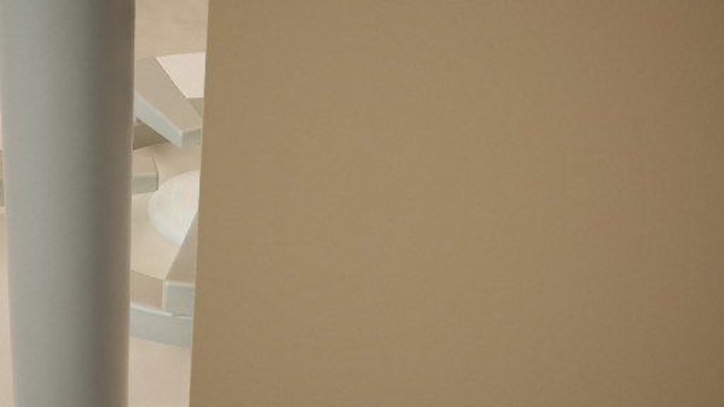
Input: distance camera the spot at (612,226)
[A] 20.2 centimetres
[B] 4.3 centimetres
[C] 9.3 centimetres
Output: A
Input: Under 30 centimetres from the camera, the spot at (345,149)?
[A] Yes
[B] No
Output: A
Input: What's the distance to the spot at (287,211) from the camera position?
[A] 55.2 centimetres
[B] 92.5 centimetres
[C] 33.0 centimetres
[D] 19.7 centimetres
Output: D
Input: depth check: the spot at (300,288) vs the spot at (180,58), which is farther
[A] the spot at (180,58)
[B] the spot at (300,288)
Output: A
